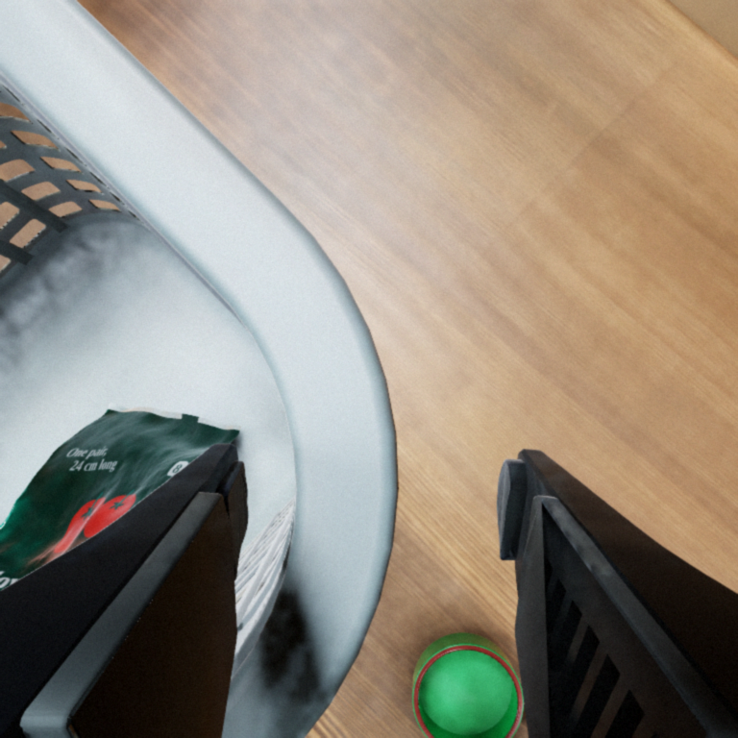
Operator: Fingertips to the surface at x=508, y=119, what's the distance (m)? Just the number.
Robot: 0.357
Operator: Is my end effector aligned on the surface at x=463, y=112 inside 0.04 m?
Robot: Nope.
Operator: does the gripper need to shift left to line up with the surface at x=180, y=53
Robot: Yep.
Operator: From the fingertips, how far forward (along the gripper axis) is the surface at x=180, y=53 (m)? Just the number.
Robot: 0.387
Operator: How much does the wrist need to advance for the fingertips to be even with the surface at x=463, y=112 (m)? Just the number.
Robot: 0.350
